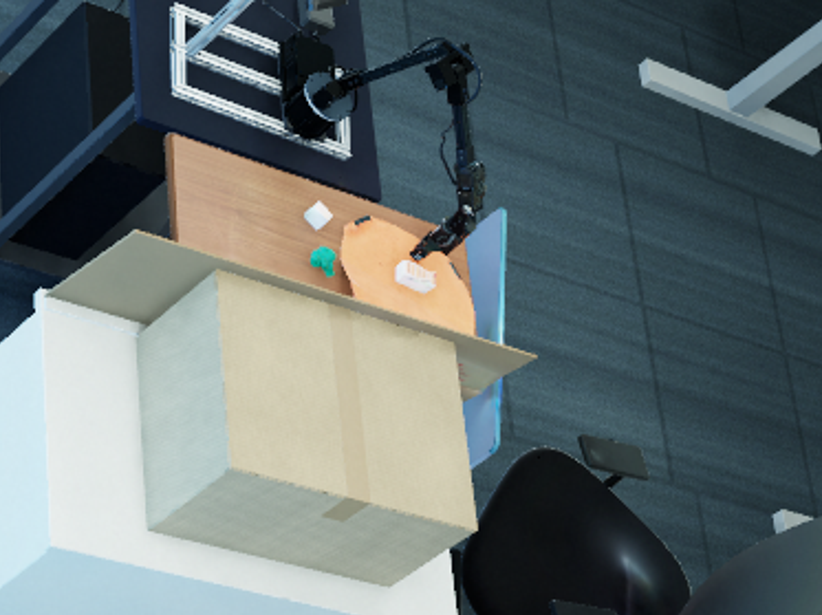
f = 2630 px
Q1. Determine the physical width of the large cardboard box at (300, 417). Answer in cm. A rough figure will do. Spell it out.
A1. Fifty-seven centimetres.

Q2. How far into the scene is the large cardboard box at (300, 417), counting from the camera in cm? A rough figure will do. Spell it out.
A2. Four hundred twenty-seven centimetres.

